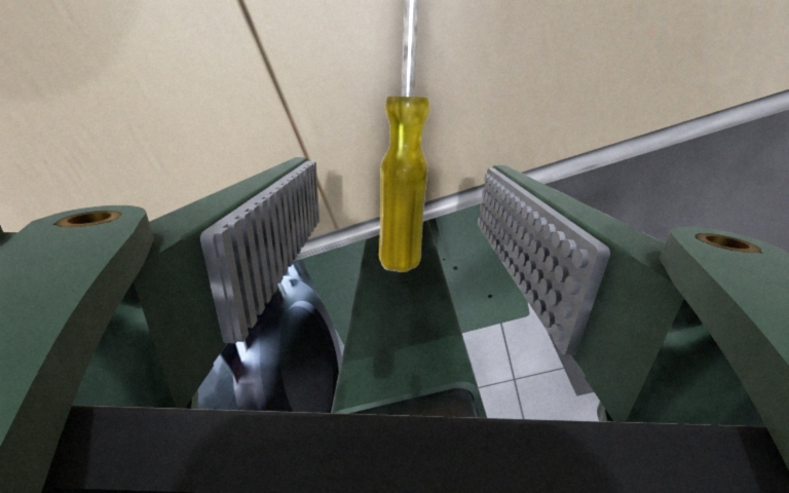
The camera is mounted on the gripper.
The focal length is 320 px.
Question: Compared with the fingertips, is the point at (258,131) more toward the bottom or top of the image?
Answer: Top

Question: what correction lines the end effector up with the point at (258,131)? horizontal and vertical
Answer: 6.9 cm left and 1.7 cm up

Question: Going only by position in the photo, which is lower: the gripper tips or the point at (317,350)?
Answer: The point at (317,350)

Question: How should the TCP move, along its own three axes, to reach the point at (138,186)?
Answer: 13.6 cm left, 1.0 cm down and 5.1 cm forward

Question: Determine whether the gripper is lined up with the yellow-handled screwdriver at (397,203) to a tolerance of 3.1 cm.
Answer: Yes

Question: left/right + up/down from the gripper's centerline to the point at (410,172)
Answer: 0.5 cm right and 0.2 cm up

